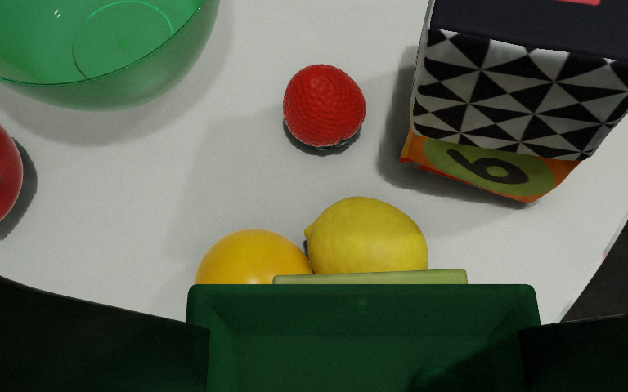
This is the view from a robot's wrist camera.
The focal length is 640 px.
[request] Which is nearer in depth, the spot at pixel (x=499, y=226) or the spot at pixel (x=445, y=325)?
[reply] Closer: the spot at pixel (x=445, y=325)
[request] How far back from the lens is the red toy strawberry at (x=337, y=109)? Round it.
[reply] It's about 13 inches away.
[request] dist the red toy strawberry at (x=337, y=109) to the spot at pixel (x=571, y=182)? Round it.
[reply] About 5 inches.
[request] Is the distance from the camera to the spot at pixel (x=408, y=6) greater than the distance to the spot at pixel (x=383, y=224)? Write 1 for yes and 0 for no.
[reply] 1
